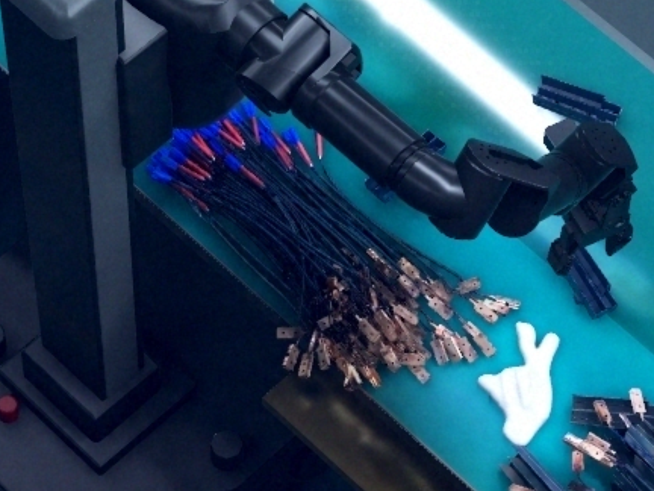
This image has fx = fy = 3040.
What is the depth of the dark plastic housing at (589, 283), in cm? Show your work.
True size ≈ 5.4 cm
Opposite edges: (573, 295), (603, 274)
Size in the image = √((603 - 573)² + (295 - 274)²) = 37 px
Depth = focal length × true size / size in the image = 3040 × 5.4 / 37 = 443.7 cm
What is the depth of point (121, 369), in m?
4.75
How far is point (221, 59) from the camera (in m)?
4.06
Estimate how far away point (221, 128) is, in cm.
458.8
